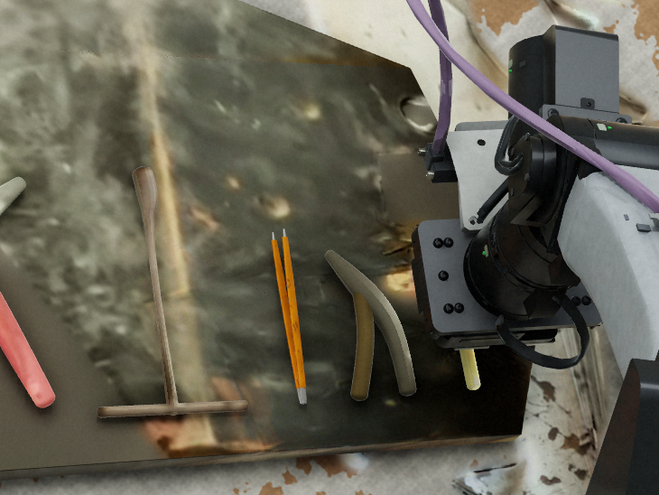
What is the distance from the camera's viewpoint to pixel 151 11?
2.043m

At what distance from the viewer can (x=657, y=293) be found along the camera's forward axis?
1.661 m

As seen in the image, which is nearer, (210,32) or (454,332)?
(454,332)

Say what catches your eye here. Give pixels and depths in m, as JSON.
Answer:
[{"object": "olive-brown pliers", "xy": [386, 322], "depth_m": 2.011}, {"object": "orange tweezers", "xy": [294, 348], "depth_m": 1.994}]

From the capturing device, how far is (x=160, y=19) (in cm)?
204.3

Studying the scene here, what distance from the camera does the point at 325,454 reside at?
2.006 m

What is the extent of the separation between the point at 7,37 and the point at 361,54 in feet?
0.700

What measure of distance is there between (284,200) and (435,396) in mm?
143

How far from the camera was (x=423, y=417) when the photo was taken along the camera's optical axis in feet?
6.602

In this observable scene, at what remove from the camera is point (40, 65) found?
6.600ft

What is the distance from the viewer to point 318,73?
2.062 metres

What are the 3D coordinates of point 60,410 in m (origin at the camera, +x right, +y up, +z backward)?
(-0.150, -0.091, -1.950)

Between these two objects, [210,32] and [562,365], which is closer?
[562,365]

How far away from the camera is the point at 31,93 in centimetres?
200.5

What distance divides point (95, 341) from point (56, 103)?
0.470ft

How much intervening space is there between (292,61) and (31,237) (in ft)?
0.646

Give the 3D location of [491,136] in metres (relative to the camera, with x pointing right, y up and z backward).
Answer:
(0.091, 0.062, -1.979)
